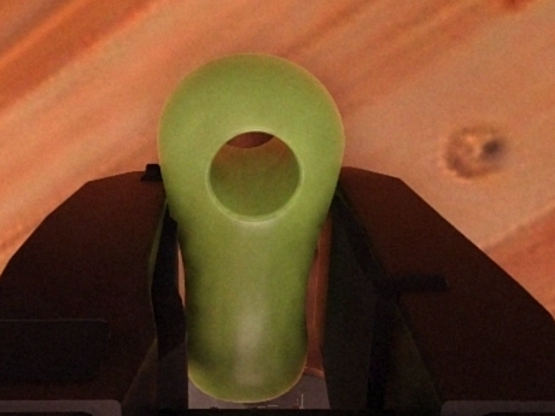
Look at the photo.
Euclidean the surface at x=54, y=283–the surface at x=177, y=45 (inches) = 1.9
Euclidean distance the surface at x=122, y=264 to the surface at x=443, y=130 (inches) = 2.4
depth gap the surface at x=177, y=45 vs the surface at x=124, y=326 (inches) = 1.7
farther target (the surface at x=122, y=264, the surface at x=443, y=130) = surface at x=443, y=130
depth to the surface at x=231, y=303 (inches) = 3.9
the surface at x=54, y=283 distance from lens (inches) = 3.0
